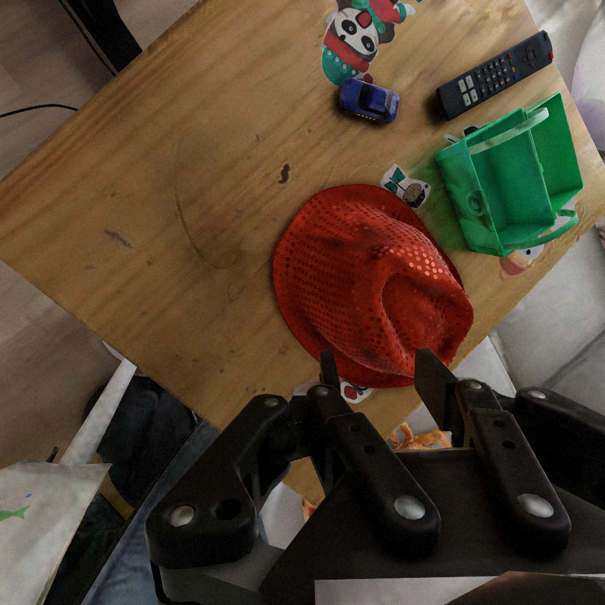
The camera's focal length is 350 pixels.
Is 48 cm more than the distance from the fingertips to the black remote control located at (450,107)?
Answer: yes
Relative move from jaws to the red hat located at (408,290)? Roughly is fine. Reply in plain English.
Answer: To get to the red hat located at (408,290): 6 cm to the right, 0 cm up and 16 cm forward.
Break down the path from the hand to the green box located at (494,178) into its three gripper-frame parts. Roughly is fine. Answer in a sentence.
Answer: Head 20 cm to the right, 11 cm up and 30 cm forward.
tcp to the spot at (87,159) along the approach axis, how far
Roughly is fine. Tell me briefly.
Answer: 19 cm.
By how much should the gripper move forward to bring its tips level with the spot at (124,217)? Roughly is fine. Tell me briefly.
Answer: About 19 cm along the axis.
Under 87 cm from my fingertips to the spot at (455,112)?
Answer: yes
What lateral and vertical jog brings the TCP onto the line toward the spot at (124,217)? Roughly is fine. Answer in a sentence.
Answer: Shift it 21 cm to the left and 7 cm up.
In the hand cam, gripper up or down to aim squarely at the spot at (87,159)? Answer in a sentence.
Answer: Shift up.
